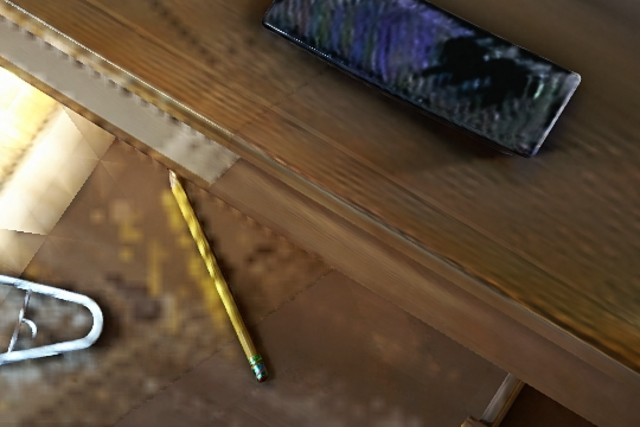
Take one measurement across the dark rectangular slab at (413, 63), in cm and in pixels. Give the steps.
Actual span ~ 6.5 cm
Edges: (395, 100), (442, 8)
Apparent span = sqrt((442 - 395)**2 + (100 - 8)**2) = 103 px
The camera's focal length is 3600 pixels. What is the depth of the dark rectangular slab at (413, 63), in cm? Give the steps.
Depth = focal length * actual span / apparent span = 3600 * 6.5 / 103 = 227.2 cm
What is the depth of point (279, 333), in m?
2.570
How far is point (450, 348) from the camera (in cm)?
256.8
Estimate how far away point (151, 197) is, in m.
2.604
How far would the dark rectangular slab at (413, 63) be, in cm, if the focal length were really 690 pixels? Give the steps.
Depth = focal length * actual span / apparent span = 690 * 6.5 / 103 = 43.5 cm
